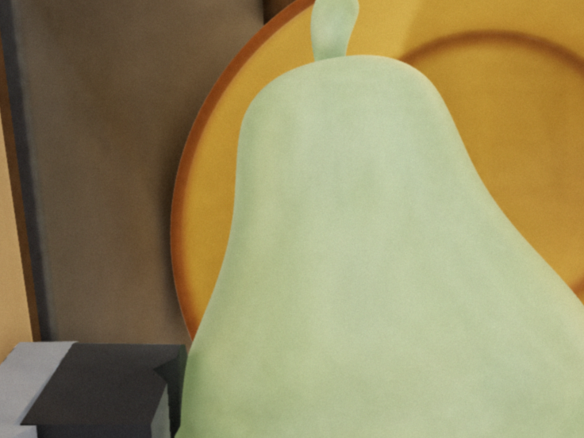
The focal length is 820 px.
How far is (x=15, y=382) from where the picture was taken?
0.065 meters

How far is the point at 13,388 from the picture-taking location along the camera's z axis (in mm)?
64

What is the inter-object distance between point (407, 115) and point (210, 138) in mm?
48

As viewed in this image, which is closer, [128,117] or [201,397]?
[201,397]

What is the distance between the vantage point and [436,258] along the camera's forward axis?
0.065 m

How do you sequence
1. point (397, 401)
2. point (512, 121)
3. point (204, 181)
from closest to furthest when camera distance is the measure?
point (397, 401) < point (204, 181) < point (512, 121)

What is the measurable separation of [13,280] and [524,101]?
9.3 cm

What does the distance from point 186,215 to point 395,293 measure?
0.059m

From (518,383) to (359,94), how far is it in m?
0.027

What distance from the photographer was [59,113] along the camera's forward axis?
89 millimetres

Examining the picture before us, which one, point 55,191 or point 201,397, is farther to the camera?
point 55,191

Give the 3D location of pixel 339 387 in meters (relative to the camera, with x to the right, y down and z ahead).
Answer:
(0.003, 0.012, 0.060)

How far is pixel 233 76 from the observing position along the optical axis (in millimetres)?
107

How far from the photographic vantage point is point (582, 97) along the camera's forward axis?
0.453ft

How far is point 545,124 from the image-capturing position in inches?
5.56

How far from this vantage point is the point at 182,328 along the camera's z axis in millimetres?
125

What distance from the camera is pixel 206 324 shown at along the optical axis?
0.240 feet

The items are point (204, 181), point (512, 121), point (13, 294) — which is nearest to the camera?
point (13, 294)

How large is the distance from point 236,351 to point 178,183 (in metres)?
0.050

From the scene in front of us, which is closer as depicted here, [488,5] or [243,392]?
[243,392]

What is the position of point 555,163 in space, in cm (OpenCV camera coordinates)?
(4.6, -1.0, 14.3)

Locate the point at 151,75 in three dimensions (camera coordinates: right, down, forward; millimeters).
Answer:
(-19, -19, 109)
